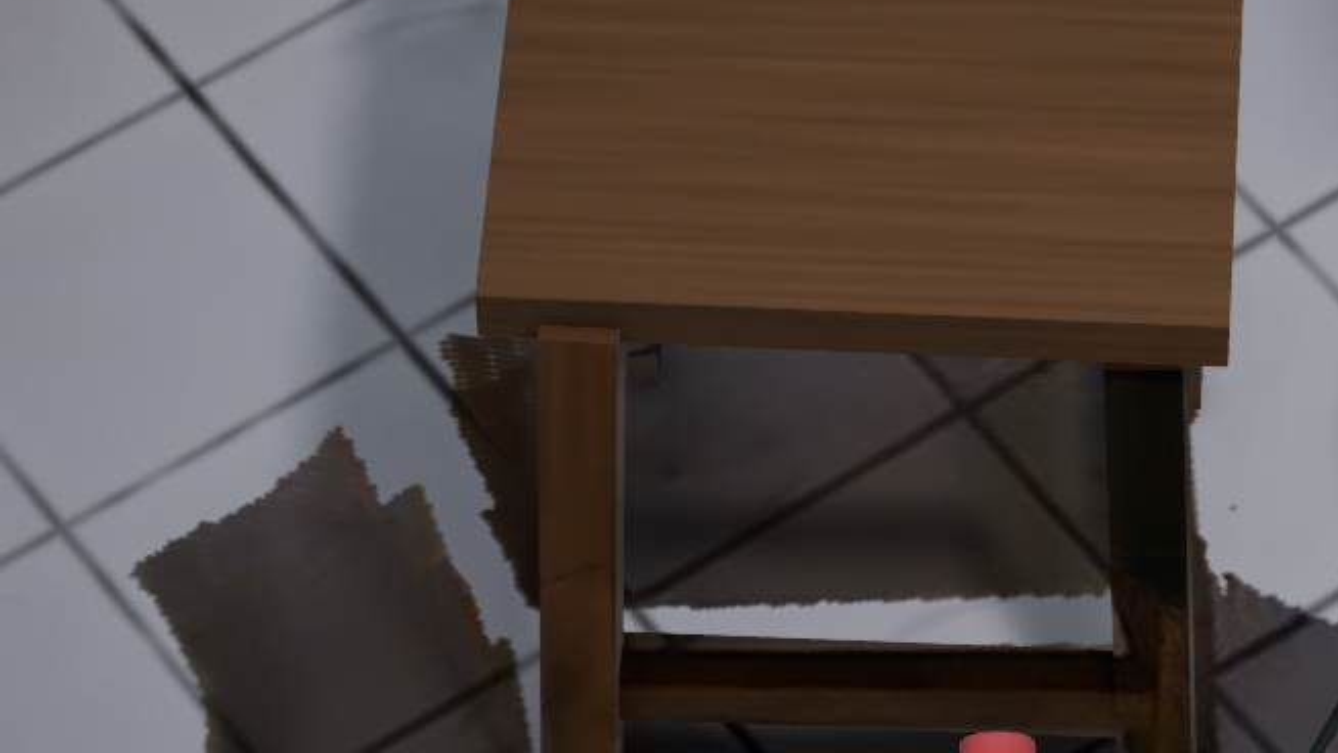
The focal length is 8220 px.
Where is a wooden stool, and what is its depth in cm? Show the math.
Location: (909, 21)
Opposite edges: (479, 259), (1231, 290)
Size in pixels = sqrt((1231 - 479)^2 + (290 - 259)^2) = 753 px
Actual size ≈ 25.0 cm
Distance = focal length * actual size / size in pixels = 8220 * 25.0 / 753 = 272.9 cm
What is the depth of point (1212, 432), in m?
3.061
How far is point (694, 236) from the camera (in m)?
2.735
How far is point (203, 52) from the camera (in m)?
3.171
